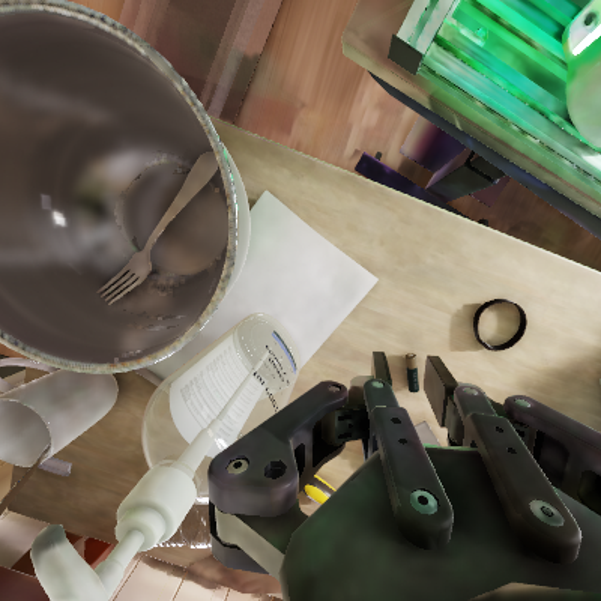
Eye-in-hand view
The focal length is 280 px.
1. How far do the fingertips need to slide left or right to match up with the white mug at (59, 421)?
Left by 34.1 cm
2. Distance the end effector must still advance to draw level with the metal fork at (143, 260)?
14.5 cm
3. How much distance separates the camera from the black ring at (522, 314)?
33.6 cm
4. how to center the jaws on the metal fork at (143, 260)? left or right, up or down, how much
Left by 26.8 cm, up by 5.2 cm
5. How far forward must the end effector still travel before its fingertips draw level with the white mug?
8.7 cm
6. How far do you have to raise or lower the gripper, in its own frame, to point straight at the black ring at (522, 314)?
Down by 1.4 cm
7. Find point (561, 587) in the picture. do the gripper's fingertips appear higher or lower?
Higher
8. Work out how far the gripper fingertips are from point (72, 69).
34.6 cm
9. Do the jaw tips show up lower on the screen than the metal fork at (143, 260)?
Yes
